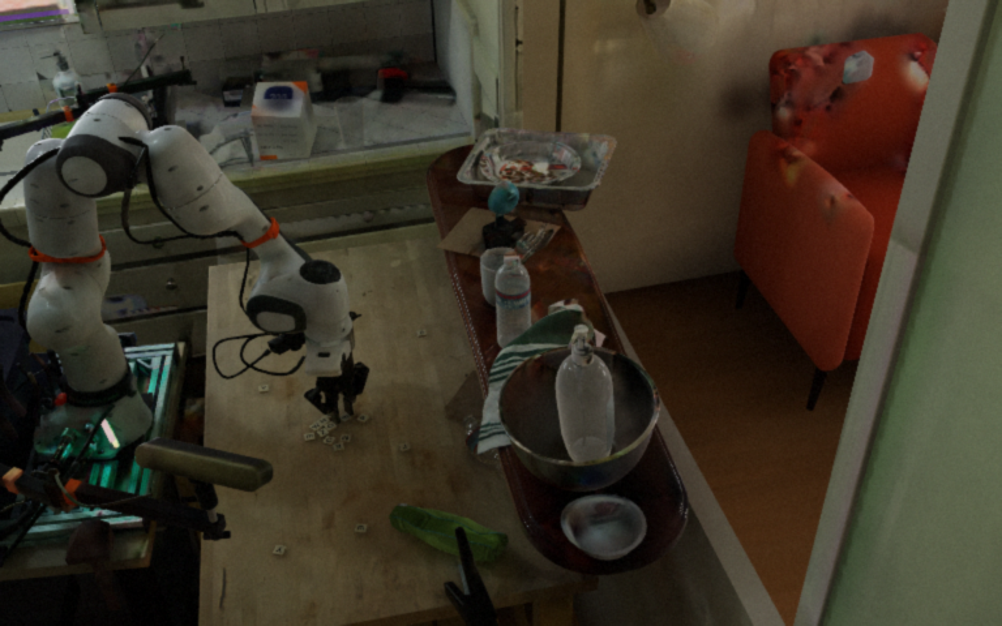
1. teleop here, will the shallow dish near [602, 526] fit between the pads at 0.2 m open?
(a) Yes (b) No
(a)
